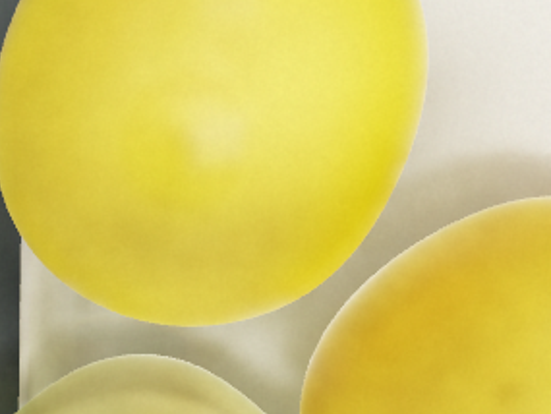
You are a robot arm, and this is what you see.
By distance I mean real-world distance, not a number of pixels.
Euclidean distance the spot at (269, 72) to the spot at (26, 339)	113 millimetres
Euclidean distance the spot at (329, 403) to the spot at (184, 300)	47 millimetres
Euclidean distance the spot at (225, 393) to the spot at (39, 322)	50 millimetres
